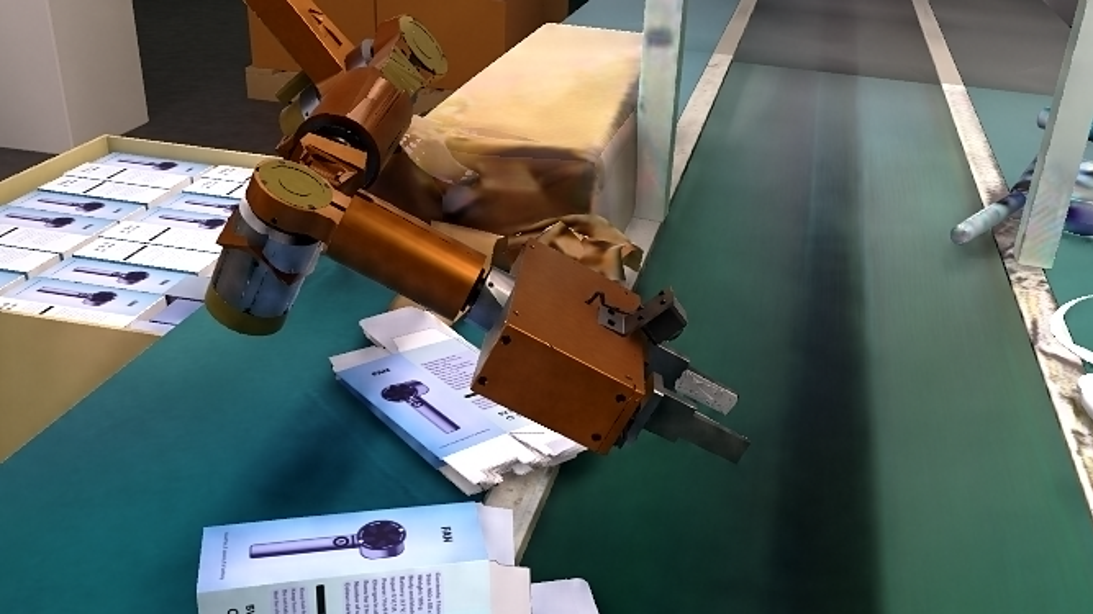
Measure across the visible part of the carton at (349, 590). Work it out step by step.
Real size ≈ 18.2 cm
Endpoints: (198, 604), (530, 574)
Size in the image = √((530 − 198)² + (604 − 574)²) = 333 px
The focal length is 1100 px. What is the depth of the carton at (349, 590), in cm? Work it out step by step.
Depth = focal length × real size ÷ size in the image = 1100 × 18.2 ÷ 333 = 60.1 cm
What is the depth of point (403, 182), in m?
1.08
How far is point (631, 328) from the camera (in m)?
0.64
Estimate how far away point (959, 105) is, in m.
1.96
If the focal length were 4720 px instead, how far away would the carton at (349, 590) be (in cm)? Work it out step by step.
Depth = focal length × real size ÷ size in the image = 4720 × 18.2 ÷ 333 = 258.0 cm
